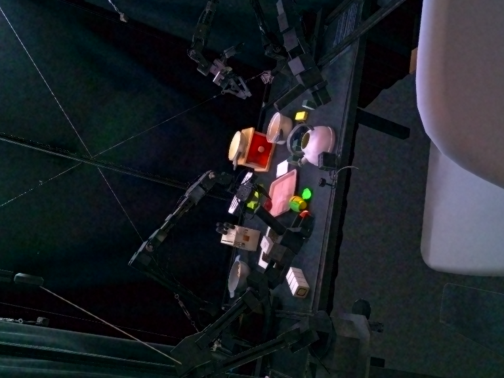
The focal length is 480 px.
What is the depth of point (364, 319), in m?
1.013
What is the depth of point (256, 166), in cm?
189.1
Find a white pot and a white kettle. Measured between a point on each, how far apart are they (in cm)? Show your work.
White pot: pixel (279, 136), depth ≈ 173.9 cm
White kettle: pixel (317, 142), depth ≈ 141.1 cm
Difference in the image plane ≈ 12.1 cm
Depth difference = 173.9 - 141.1 = 32.8 cm
Distance = sqrt(difference in the image plane^2 + depth difference^2) = sqrt(12.1^2 + 32.8^2) = 35.0 cm
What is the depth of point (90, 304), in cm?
173.3
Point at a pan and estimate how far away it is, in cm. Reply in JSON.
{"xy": [234, 151], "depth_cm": 195.6}
